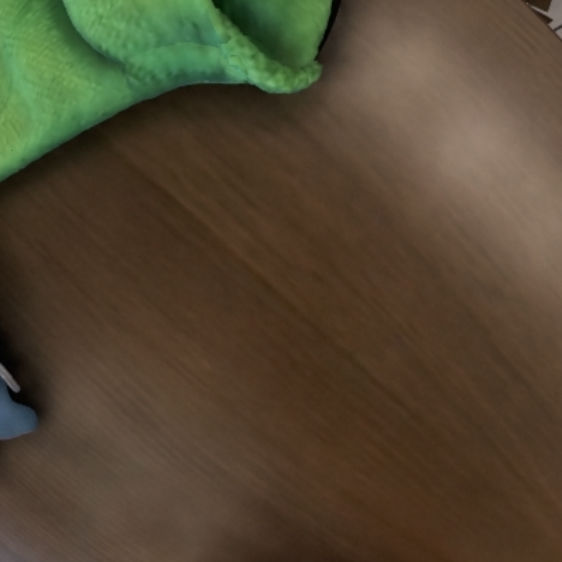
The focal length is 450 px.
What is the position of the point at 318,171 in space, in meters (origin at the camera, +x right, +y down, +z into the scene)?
(0.009, -0.028, 0.113)

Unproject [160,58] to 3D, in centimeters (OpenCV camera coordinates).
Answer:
(-2.8, -5.1, 9.2)

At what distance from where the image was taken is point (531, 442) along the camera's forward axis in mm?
117

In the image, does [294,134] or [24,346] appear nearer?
[294,134]

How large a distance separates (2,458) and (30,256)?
8.5cm

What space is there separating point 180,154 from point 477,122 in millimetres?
78

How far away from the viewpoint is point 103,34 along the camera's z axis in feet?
0.287

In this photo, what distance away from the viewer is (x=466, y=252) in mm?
111

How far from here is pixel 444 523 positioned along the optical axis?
126mm

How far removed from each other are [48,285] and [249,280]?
65mm

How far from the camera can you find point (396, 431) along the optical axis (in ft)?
0.402

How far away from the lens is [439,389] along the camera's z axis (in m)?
0.118

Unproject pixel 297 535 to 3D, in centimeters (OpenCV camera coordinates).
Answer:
(0.4, 8.5, 13.4)

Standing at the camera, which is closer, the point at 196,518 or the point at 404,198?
the point at 404,198

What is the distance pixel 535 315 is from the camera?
0.111 m

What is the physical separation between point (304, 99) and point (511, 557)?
0.547 ft

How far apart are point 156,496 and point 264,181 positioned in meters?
0.109

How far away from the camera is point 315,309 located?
11.9 centimetres

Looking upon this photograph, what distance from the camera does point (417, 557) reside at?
0.130 meters

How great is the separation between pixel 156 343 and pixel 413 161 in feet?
0.285
